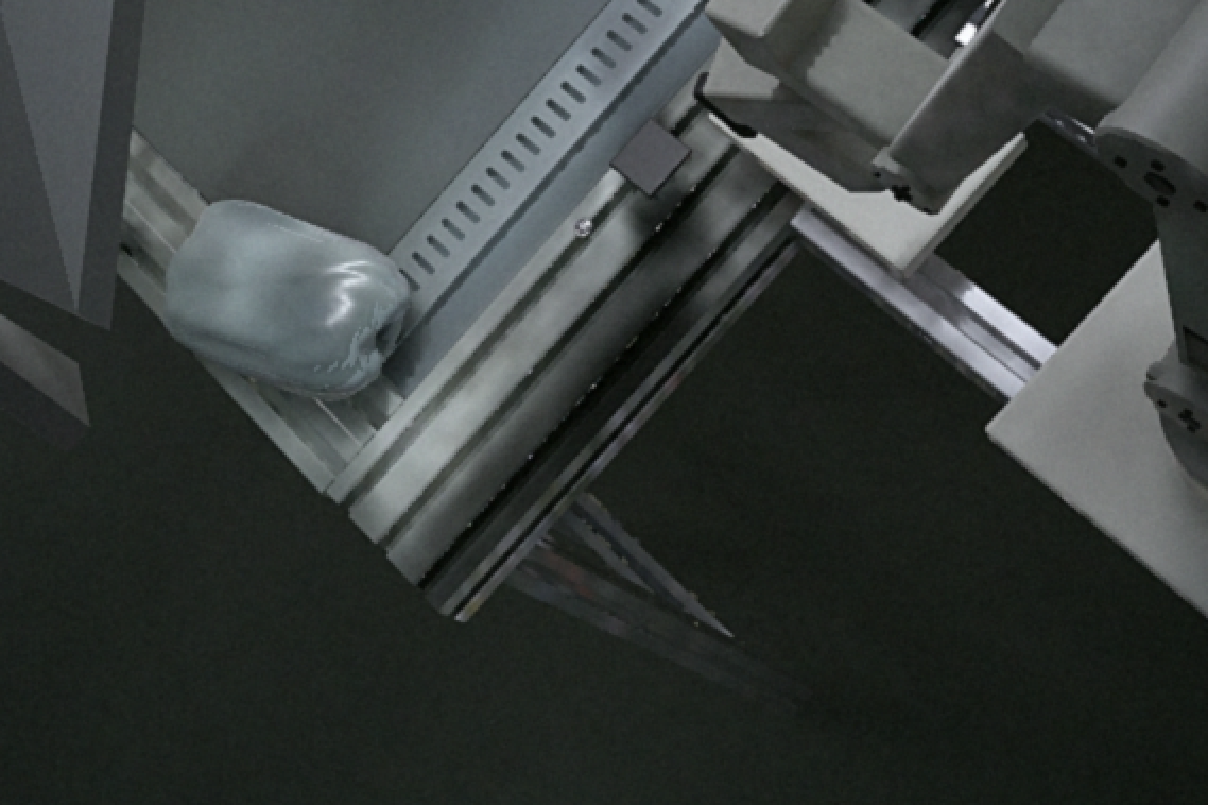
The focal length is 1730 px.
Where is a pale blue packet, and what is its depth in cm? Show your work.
Position in the image: (340, 294)
Opposite edges: (254, 378), (311, 225)
Apparent span = √((311 − 254)² + (378 − 225)²) = 163 px
Physical span ≈ 7.9 cm
Depth = focal length × physical span ÷ apparent span = 1730 × 7.9 ÷ 163 = 83.8 cm
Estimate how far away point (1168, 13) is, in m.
0.386
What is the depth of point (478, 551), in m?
0.796
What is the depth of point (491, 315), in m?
0.827
